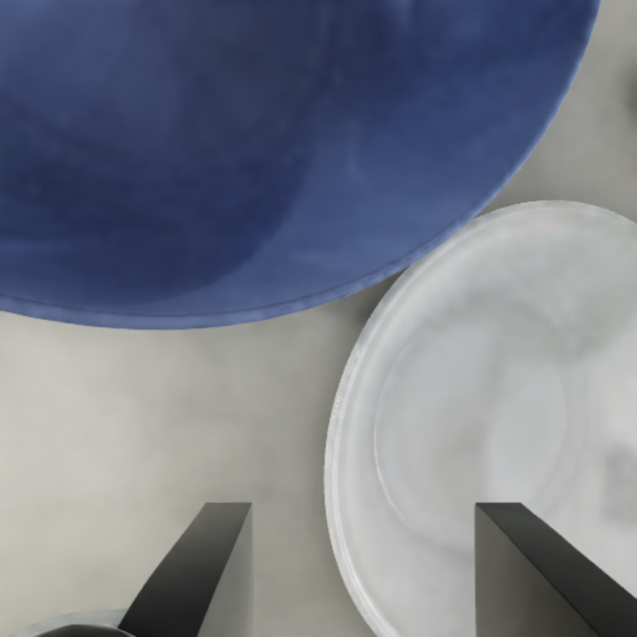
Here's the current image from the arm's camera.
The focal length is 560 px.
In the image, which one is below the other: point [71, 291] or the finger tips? the finger tips
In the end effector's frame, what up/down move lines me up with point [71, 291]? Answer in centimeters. up 4.1 centimeters
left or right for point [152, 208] left
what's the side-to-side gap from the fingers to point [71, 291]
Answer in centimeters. left 4.8 centimeters
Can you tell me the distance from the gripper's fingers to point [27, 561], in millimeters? 104 millimeters
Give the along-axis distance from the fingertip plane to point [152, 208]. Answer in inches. 2.2 inches
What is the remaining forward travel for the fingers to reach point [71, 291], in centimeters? 1.2 centimeters
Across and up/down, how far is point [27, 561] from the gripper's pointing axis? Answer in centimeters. left 8.0 centimeters / down 2.4 centimeters
